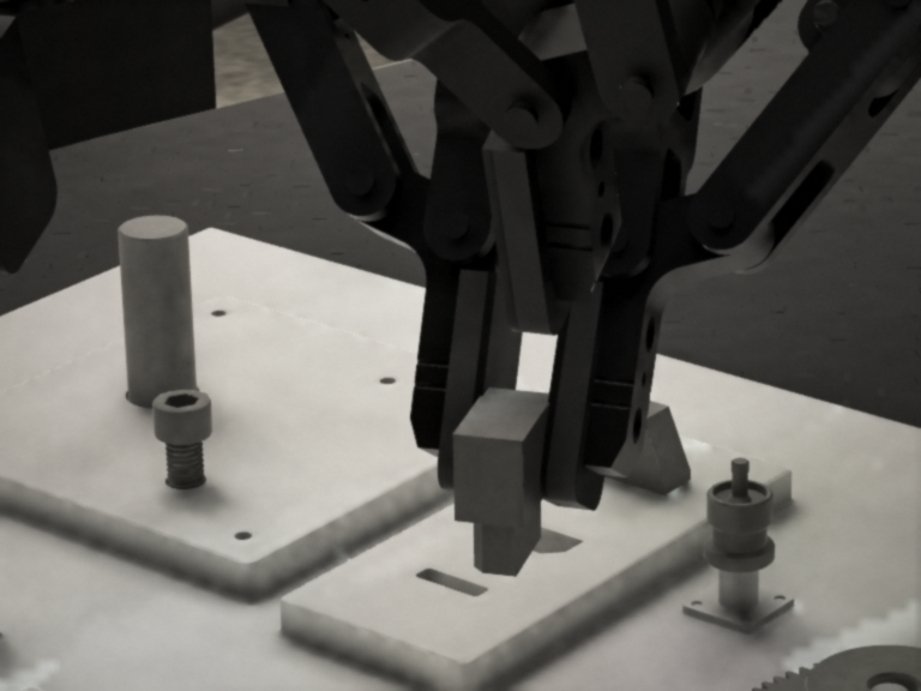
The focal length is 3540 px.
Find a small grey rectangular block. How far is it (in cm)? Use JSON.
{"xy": [494, 499], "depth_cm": 59.4}
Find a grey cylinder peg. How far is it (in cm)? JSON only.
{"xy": [163, 349], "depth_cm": 81.9}
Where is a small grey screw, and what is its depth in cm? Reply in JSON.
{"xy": [180, 415], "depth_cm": 77.3}
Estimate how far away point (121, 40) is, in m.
1.195
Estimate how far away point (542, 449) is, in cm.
60.2
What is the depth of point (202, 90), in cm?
122.1
